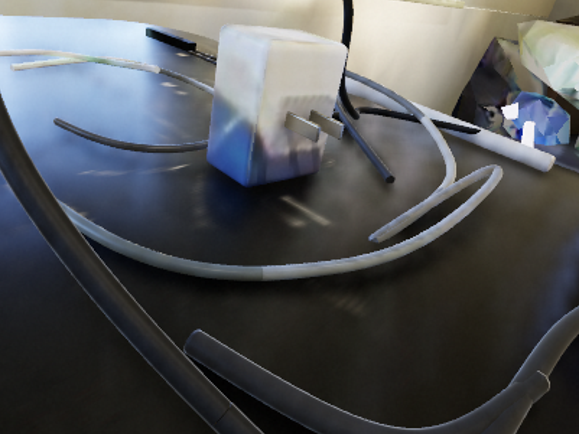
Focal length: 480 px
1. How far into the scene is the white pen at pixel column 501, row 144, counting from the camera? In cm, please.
29.3 cm
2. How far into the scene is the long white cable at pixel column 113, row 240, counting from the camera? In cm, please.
13.2 cm
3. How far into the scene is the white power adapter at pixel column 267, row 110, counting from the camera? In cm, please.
17.2 cm
